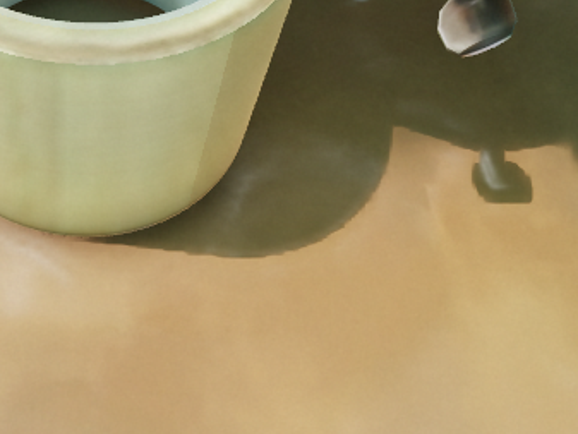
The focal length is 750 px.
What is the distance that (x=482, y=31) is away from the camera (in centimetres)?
16.0

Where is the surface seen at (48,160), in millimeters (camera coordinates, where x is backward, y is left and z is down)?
(-153, 51, -12)

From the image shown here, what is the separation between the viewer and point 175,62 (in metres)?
0.132

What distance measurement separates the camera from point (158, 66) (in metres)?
0.131

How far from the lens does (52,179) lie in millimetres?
160

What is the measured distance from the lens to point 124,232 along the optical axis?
190mm

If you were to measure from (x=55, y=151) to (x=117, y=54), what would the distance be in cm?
3.4

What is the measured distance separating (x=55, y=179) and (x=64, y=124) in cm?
2.3

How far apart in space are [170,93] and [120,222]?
0.054 metres

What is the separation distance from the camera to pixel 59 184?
0.162m

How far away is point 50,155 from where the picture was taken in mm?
151

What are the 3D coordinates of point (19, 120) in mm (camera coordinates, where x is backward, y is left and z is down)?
(-140, 53, -19)

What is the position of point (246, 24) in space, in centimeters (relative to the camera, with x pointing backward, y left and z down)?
(-13.7, 0.8, -3.5)

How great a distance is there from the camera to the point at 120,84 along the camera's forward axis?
0.433ft

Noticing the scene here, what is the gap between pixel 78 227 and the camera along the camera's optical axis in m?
0.182
